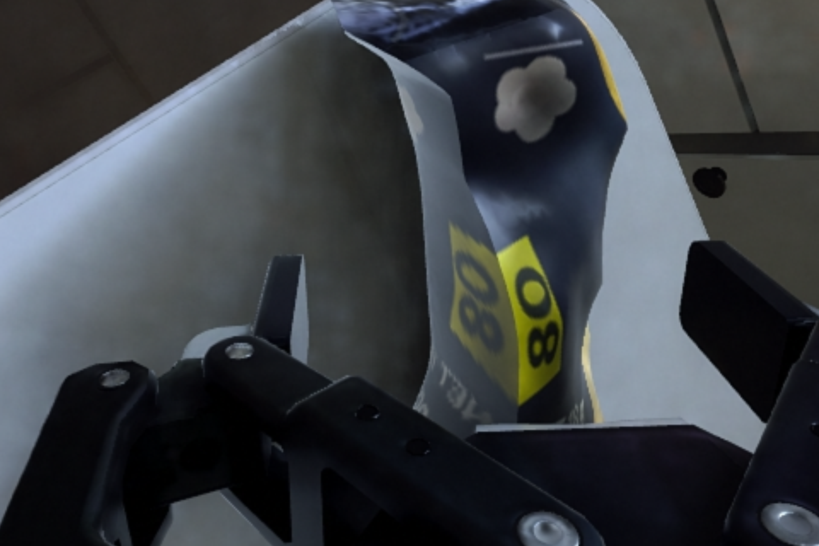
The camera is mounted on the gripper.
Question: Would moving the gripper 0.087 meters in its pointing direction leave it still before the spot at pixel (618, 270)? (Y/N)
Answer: N

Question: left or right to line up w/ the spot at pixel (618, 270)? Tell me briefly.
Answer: Confirmed: right.

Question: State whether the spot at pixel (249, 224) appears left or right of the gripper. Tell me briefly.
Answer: Confirmed: left.

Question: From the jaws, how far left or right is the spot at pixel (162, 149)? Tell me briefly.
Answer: Probably 0.077 meters left.

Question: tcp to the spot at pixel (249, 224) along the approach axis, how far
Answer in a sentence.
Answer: The spot at pixel (249, 224) is 0.015 meters ahead.

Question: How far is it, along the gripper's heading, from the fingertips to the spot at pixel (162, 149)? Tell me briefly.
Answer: 0.011 meters ahead.

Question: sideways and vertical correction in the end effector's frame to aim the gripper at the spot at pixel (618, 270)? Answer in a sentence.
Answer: It's 0.061 meters right and 0.034 meters down in the gripper's frame.

